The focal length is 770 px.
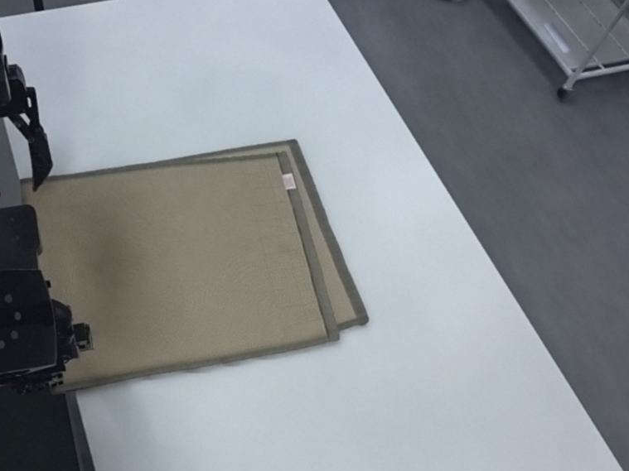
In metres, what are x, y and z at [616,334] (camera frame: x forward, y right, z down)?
(2.050, 0.786, 0.257)

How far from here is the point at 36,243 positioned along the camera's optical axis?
2.383 ft

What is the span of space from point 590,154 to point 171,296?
179.3cm

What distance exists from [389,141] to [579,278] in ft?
3.702

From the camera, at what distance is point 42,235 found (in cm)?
102.2

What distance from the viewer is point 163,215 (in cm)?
107.3

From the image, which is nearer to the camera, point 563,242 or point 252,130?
point 252,130

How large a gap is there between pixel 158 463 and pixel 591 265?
63.33 inches

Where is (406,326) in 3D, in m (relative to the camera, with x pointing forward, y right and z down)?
(1.033, 0.122, 0.121)

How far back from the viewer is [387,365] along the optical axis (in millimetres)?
996

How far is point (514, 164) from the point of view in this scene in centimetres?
235.2

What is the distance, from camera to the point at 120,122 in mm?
1166

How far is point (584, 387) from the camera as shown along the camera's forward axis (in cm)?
194.1

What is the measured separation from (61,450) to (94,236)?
500 millimetres

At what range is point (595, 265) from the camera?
217.3 cm

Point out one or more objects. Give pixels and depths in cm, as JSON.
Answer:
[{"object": "rack", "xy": [620, 10], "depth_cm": 229.2}]

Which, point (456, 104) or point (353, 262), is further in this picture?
point (456, 104)

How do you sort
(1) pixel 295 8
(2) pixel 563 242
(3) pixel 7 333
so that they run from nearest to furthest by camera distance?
(3) pixel 7 333, (1) pixel 295 8, (2) pixel 563 242
